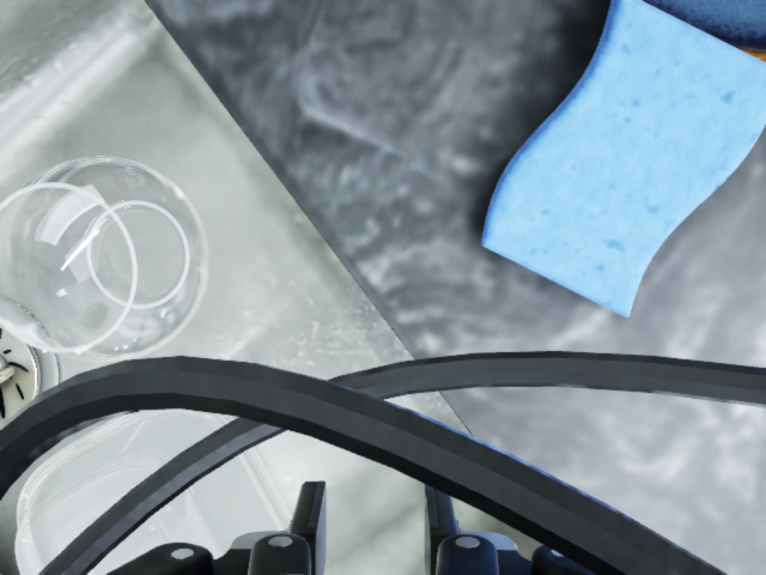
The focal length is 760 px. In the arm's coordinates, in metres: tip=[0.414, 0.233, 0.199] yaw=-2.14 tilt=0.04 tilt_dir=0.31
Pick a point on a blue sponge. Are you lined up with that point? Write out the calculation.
Blue sponge: at (639, 85)
Spot straight below the gripper: (394, 358)
Offset right in the image ~ 0.096 m
Offset up in the image ~ 0.132 m
Image right, in the arm's axes = (cos(yaw), sin(yaw)) = (cos(-2.14), sin(-2.14)) = (-0.539, -0.842)
Image up, in the arm's axes = (-sin(yaw), cos(yaw)) = (0.842, -0.539)
Move = offset right * image right + offset up * image up = 0.096 * (-0.539, -0.842) + 0.132 * (0.842, -0.539) = (0.059, -0.152) m
Goal = tip + move = (0.414, 0.233) + (0.059, -0.152) = (0.473, 0.081) m
Distance to move = sqrt(0.059**2 + (-0.152)**2) = 0.163 m
Lined up (within 0.02 m)? 0.163 >= 0.02, so no
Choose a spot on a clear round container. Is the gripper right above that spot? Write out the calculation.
Clear round container: at (127, 234)
Spot straight below the gripper: (394, 358)
Offset right in the image ~ -0.132 m
Offset up in the image ~ 0.077 m
Image right, in the arm's axes = (cos(yaw), sin(yaw)) = (cos(-2.14), sin(-2.14)) = (-0.539, -0.842)
Image up, in the arm's axes = (-sin(yaw), cos(yaw)) = (0.842, -0.539)
Move = offset right * image right + offset up * image up = -0.132 * (-0.539, -0.842) + 0.077 * (0.842, -0.539) = (0.136, 0.070) m
Goal = tip + move = (0.414, 0.233) + (0.136, 0.070) = (0.550, 0.303) m
Distance to move = sqrt(0.136**2 + 0.070**2) = 0.153 m
Lined up (within 0.02 m)? 0.153 >= 0.02, so no
